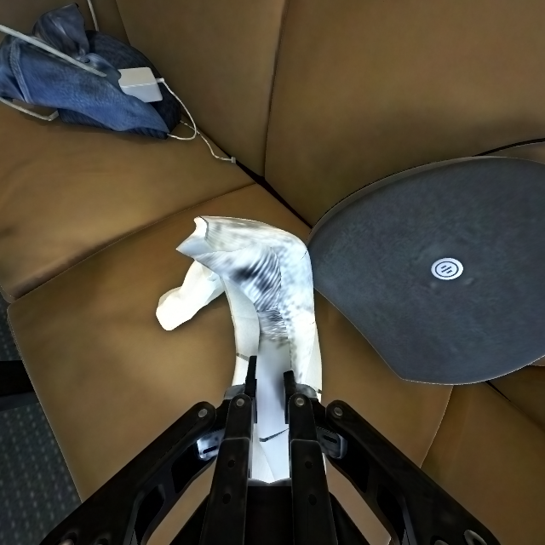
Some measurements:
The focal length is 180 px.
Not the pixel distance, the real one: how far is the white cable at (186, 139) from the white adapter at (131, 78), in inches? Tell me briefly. It comes to 5.0 in.
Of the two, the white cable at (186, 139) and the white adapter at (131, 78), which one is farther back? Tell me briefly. The white cable is further.
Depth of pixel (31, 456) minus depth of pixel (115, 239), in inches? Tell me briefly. I'd say 6.8 in.
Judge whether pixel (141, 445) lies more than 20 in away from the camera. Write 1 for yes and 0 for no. 0
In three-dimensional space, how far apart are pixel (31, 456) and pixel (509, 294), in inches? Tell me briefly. Roughly 42.0 in in a straight line.
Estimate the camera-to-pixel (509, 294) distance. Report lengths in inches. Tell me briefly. Pixel (509, 294) sits about 5.9 in away.
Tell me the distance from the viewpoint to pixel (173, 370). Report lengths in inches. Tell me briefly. 9.1 in.
